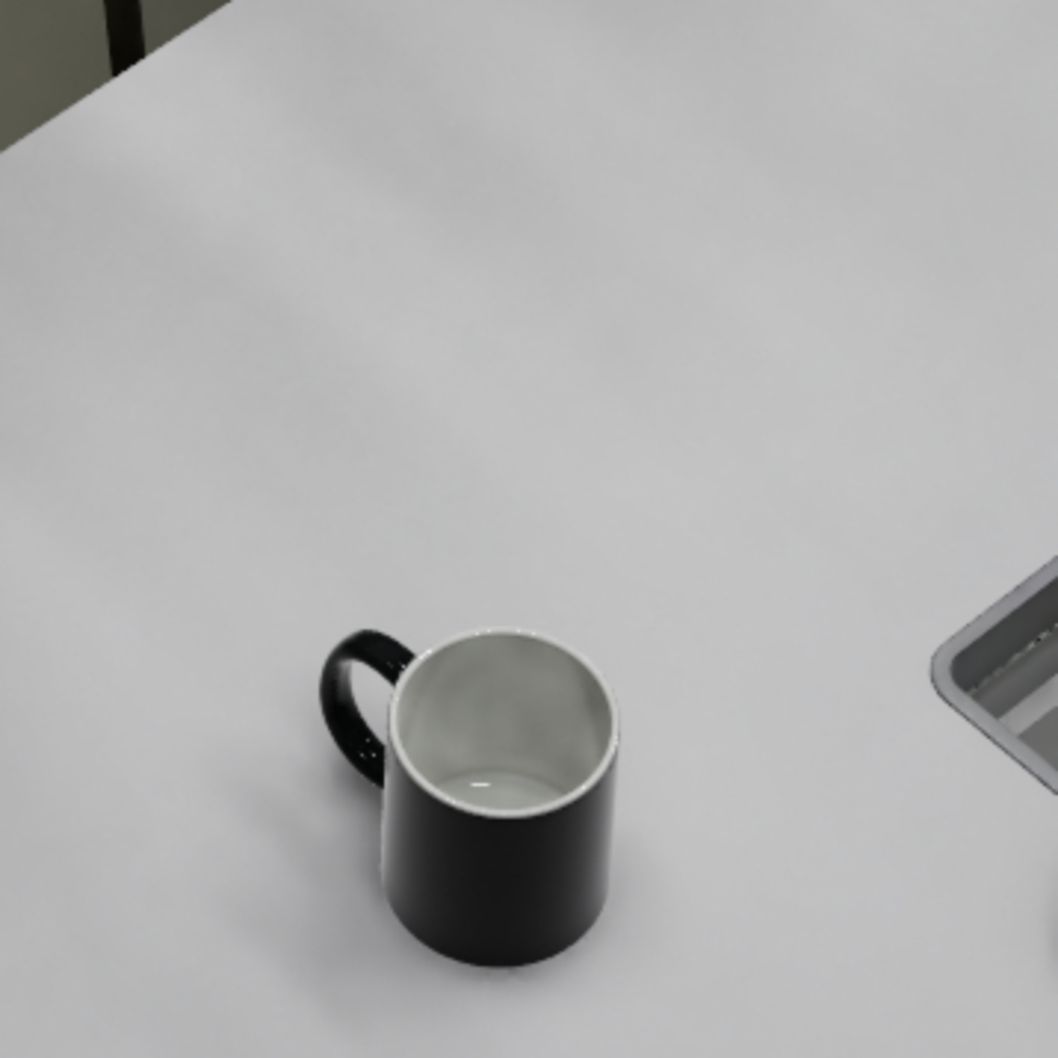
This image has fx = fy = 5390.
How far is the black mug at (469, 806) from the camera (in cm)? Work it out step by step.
Real span ~ 12.1 cm
Opposite edges: (469, 630), (469, 962)
Span in the image = 962 - 630 = 332 px
Depth = focal length * real span / span in the image = 5390 * 12.1 / 332 = 196.4 cm
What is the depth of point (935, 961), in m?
1.923
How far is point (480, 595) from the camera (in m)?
2.037
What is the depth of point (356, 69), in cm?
221.2
